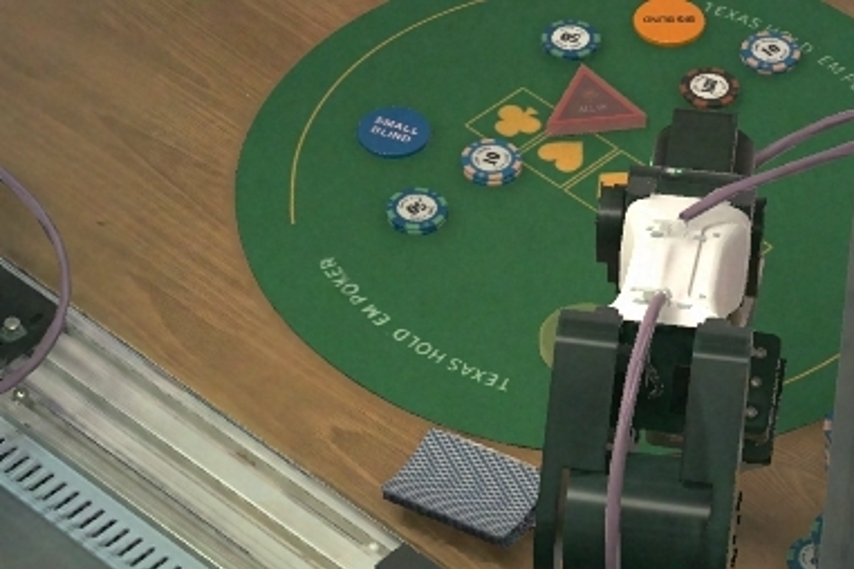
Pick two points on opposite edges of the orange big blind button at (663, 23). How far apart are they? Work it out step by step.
True size ≈ 4.7 cm
Endpoints: (634, 23), (703, 23)
Apparent size = 703 − 634 = 69 px
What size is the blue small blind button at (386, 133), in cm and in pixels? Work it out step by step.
True size ≈ 4.8 cm
Endpoints: (356, 133), (429, 133)
Apparent size = 429 − 356 = 73 px
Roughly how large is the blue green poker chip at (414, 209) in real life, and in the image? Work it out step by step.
True size ≈ 4.0 cm
Endpoints: (385, 209), (447, 209)
Apparent size = 447 − 385 = 62 px
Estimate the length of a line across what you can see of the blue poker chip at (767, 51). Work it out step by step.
True size ≈ 3.9 cm
Endpoints: (742, 51), (800, 51)
Apparent size = 800 − 742 = 58 px
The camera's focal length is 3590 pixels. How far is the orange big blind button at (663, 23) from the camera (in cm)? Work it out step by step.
Depth = focal length × true size ÷ apparent size = 3590 × 4.7 ÷ 69 = 244.5 cm
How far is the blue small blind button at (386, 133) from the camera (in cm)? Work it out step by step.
Depth = focal length × true size ÷ apparent size = 3590 × 4.8 ÷ 73 = 236.1 cm
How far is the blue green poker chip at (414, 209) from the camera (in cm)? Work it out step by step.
Depth = focal length × true size ÷ apparent size = 3590 × 4.0 ÷ 62 = 231.6 cm
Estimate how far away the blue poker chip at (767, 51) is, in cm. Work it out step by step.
Depth = focal length × true size ÷ apparent size = 3590 × 3.9 ÷ 58 = 241.4 cm
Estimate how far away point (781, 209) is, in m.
2.325
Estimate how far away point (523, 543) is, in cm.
212.0
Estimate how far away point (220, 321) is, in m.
2.247
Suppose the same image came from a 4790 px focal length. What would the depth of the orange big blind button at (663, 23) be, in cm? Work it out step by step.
Depth = focal length × true size ÷ apparent size = 4790 × 4.7 ÷ 69 = 326.3 cm
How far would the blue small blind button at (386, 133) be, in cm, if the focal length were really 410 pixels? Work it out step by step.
Depth = focal length × true size ÷ apparent size = 410 × 4.8 ÷ 73 = 27.0 cm
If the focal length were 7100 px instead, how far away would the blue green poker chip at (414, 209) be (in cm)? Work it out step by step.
Depth = focal length × true size ÷ apparent size = 7100 × 4.0 ÷ 62 = 458.1 cm
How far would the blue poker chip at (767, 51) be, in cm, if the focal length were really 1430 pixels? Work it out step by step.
Depth = focal length × true size ÷ apparent size = 1430 × 3.9 ÷ 58 = 96.2 cm
